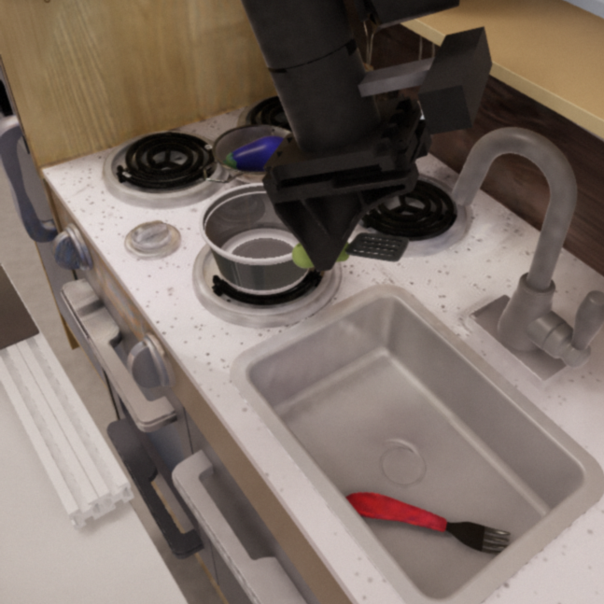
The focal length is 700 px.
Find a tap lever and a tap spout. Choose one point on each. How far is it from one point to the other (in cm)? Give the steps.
Tap lever: pixel (589, 313), depth ≈ 52.3 cm
Tap spout: pixel (561, 205), depth ≈ 50.6 cm
Offset in the image plane ≈ 8.2 cm
Depth offset = 52.3 − 50.6 = 1.7 cm
Straight-line distance = √(offset in the image plane² + depth offset²) = √(8.2² + 1.7²) = 8.4 cm
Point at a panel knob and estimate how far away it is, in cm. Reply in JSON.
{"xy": [142, 353], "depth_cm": 63.9}
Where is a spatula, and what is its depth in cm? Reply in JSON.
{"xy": [403, 242], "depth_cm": 51.6}
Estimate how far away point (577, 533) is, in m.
0.49
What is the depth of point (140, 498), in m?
1.15
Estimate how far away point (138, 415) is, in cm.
70.1
